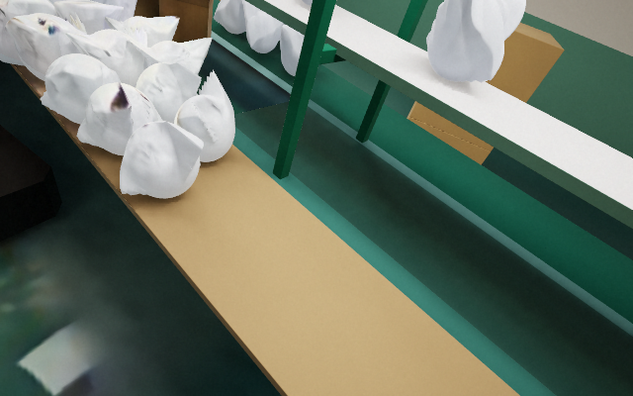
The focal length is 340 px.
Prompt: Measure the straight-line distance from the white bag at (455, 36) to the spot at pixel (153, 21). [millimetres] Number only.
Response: 942

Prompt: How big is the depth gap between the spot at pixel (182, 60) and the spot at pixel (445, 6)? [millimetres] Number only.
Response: 331

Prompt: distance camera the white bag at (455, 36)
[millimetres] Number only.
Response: 701

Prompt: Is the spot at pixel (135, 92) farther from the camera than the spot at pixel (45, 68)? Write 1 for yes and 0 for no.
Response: 0

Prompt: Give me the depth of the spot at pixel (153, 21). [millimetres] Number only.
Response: 1110

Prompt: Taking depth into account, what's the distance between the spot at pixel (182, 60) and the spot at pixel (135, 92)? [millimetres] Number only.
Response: 275

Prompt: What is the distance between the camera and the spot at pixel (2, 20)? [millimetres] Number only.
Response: 953

